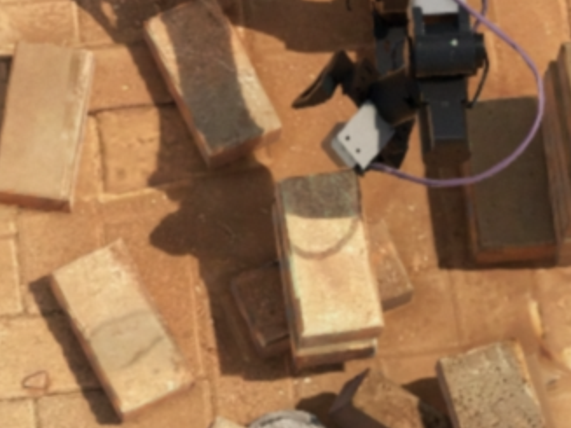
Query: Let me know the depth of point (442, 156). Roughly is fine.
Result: 3.6 meters
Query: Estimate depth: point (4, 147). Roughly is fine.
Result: 3.9 meters
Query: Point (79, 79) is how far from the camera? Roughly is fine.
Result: 3.9 meters
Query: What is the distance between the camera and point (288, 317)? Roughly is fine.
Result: 3.8 meters
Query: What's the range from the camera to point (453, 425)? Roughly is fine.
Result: 3.7 meters
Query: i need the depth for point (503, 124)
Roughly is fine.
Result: 3.9 meters
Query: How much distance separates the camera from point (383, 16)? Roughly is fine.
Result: 4.0 meters
